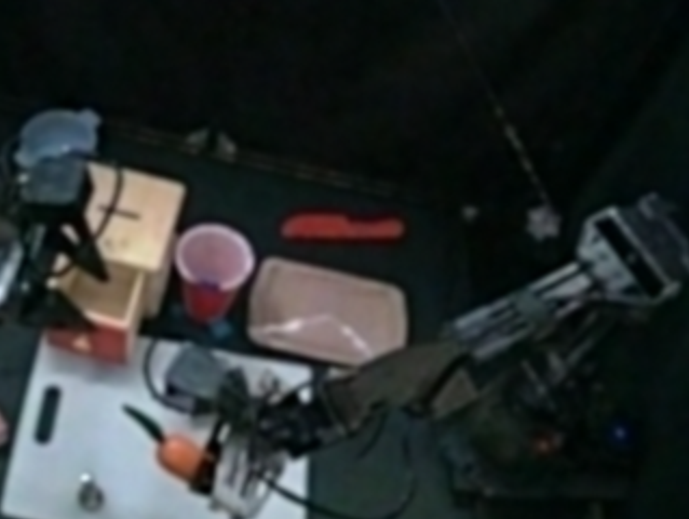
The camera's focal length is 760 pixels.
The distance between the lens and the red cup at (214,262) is one hundred three centimetres.
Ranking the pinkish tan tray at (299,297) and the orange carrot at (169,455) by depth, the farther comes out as the pinkish tan tray.
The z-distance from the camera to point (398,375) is sixty centimetres.
